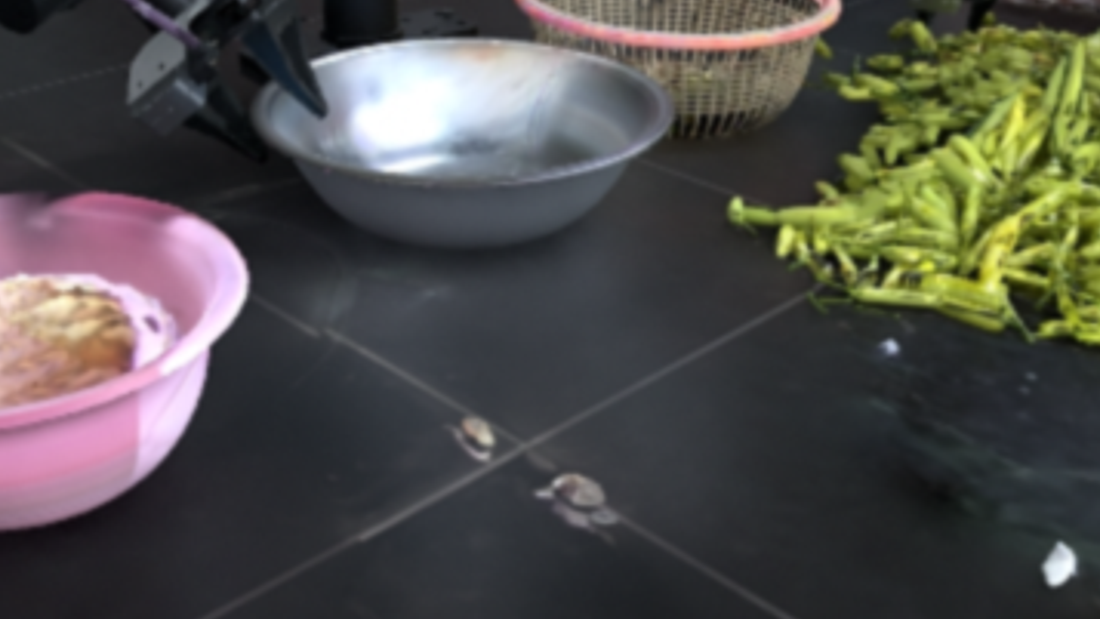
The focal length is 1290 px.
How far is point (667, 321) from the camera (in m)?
0.74
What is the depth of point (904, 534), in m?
0.57
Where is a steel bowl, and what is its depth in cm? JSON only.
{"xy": [417, 155], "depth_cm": 93.9}
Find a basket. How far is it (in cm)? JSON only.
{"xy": [553, 20], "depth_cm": 92.5}
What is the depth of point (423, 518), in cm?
58.3
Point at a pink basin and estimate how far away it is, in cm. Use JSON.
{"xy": [97, 438], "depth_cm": 53.2}
